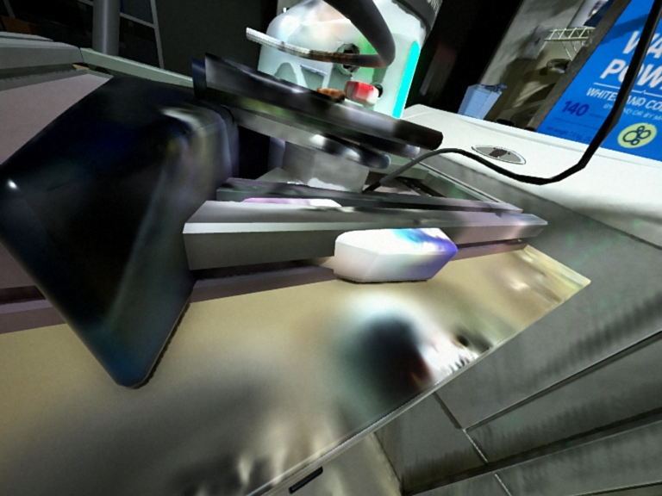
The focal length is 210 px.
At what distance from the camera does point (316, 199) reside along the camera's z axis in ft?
0.322

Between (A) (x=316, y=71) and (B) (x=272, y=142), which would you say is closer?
(B) (x=272, y=142)

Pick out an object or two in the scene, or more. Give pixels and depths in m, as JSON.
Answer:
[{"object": "light blue container", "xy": [487, 95], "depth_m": 0.506}, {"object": "multicoloured block", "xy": [396, 247], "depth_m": 0.090}, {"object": "black slab", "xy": [146, 160], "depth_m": 0.039}]

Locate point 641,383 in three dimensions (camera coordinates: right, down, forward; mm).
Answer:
(373, 163, 253)

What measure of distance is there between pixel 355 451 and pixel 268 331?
2.741 ft

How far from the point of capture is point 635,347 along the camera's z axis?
25.9cm

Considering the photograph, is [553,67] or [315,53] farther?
[553,67]

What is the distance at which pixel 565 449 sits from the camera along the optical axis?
1.004ft

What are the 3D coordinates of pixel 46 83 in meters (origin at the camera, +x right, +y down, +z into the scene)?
(-0.299, -0.174, 0.221)

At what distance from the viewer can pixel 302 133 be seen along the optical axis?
0.281 feet

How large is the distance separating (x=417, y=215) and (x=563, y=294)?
146 mm

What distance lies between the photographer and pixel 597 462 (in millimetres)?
281

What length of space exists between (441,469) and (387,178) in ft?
2.277

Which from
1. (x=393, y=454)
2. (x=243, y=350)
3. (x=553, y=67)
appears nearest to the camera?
(x=243, y=350)

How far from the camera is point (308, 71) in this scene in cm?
21.0

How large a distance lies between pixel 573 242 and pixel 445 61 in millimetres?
2324

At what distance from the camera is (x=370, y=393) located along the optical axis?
0.215 ft

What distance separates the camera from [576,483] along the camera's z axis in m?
0.299
